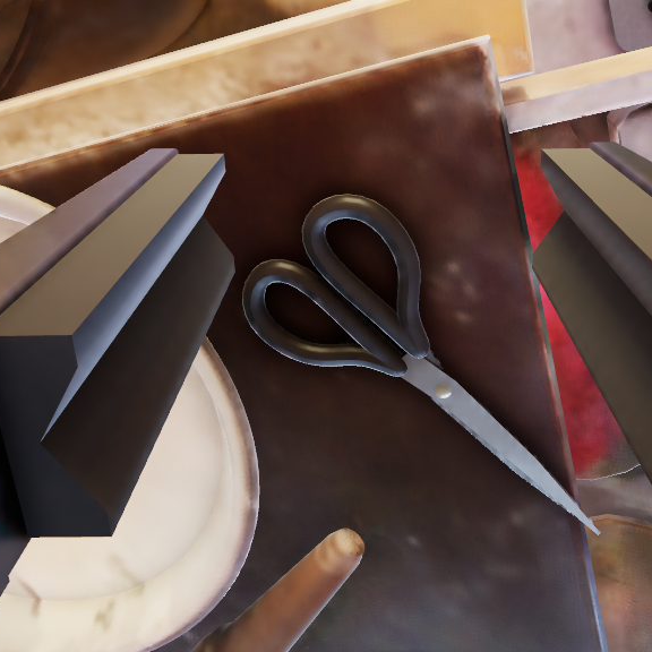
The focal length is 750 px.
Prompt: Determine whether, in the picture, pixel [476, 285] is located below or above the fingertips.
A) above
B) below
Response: B

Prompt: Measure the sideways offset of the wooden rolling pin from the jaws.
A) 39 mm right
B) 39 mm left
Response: B

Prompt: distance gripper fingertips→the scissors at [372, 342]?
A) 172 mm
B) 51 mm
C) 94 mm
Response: A

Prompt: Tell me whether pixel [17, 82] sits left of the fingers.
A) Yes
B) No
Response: A

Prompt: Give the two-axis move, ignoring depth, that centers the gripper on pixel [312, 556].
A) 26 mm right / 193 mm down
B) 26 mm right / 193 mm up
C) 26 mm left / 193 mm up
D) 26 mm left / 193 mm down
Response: D

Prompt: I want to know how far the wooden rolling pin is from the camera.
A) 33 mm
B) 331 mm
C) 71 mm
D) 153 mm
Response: B

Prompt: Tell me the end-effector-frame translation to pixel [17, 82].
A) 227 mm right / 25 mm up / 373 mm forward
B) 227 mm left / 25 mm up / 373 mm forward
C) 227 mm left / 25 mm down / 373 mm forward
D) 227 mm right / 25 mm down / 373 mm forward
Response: C

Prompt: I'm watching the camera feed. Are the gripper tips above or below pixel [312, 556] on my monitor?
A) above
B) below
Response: A

